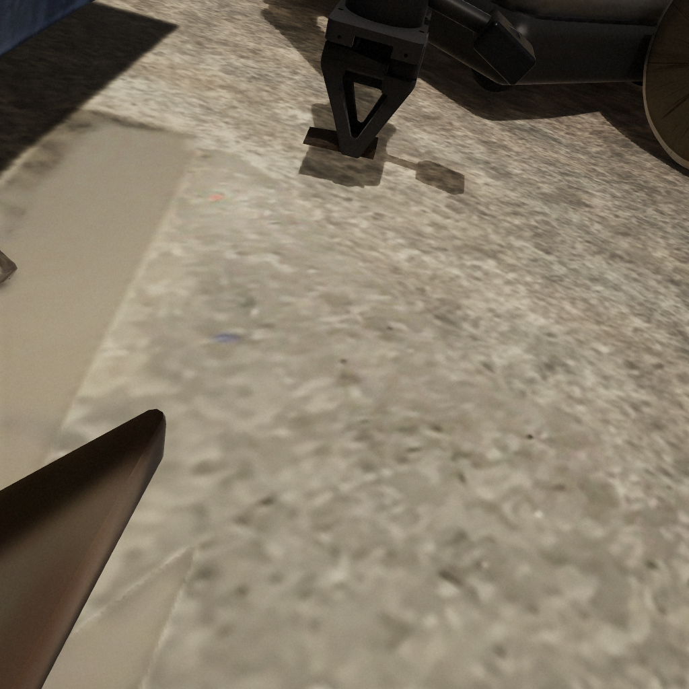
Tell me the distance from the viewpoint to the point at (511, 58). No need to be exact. 18 in
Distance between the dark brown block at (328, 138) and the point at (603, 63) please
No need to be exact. 17 in
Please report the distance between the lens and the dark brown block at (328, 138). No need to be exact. 21 in
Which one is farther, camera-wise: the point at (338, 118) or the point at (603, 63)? the point at (603, 63)
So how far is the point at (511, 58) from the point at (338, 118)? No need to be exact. 5 in
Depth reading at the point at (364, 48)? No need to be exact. 20 in
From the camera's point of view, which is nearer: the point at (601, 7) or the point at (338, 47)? the point at (338, 47)
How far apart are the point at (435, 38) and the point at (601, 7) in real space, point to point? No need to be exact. 7 in
